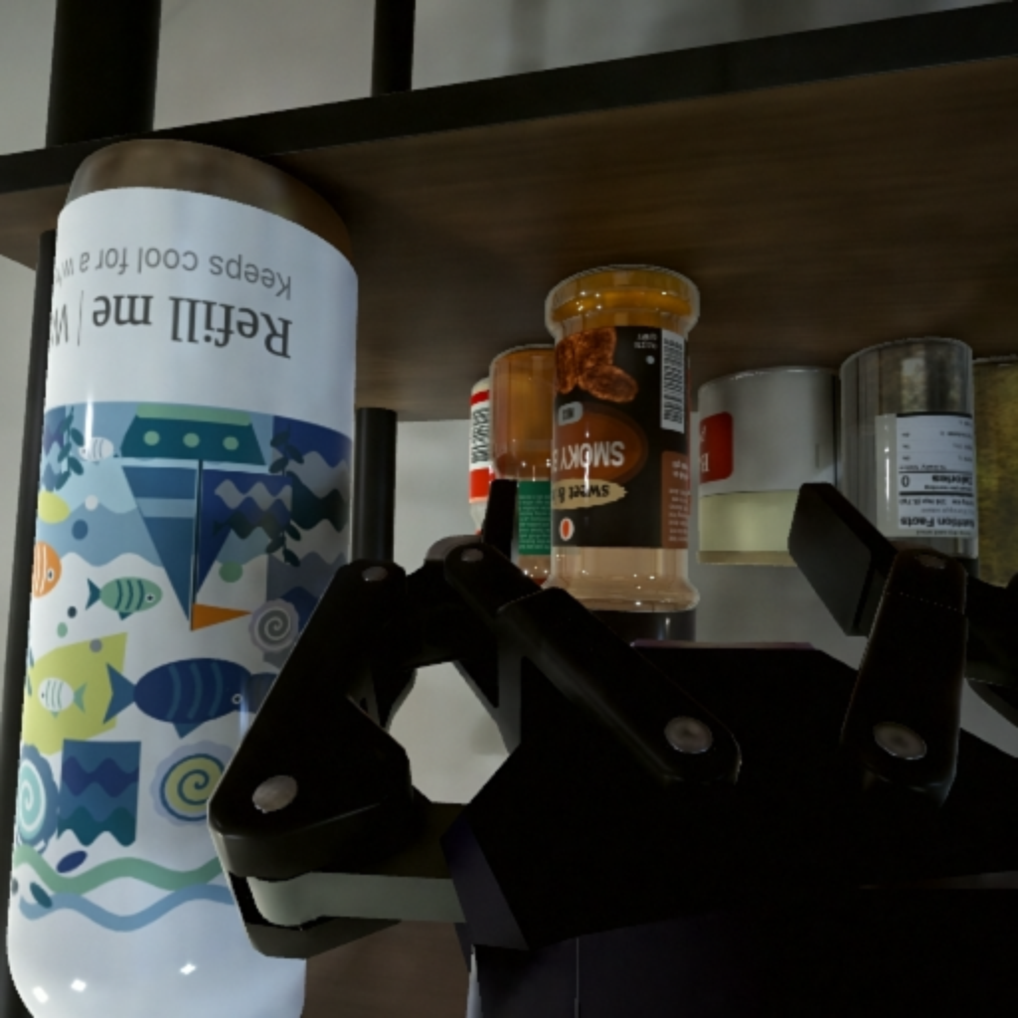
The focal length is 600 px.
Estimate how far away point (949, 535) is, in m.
0.252
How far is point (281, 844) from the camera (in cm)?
6.8
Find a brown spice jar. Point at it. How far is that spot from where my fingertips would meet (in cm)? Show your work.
Where the fingertips would meet: at (649, 497), depth ≈ 17.0 cm
Brown spice jar: at (595, 440), depth ≈ 20.1 cm
Ahead = object depth − fingertip depth = 20.1 − 17.0 = 3.1 cm
Right of the fingertips ≈ -1.1 cm
Down from the fingertips ≈ -2.0 cm
Straight-line distance = √(ahead² + right² + down²) = √(3.1² + (-1.1)² + (-2.0)²) = 3.8 cm
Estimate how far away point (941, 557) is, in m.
0.115
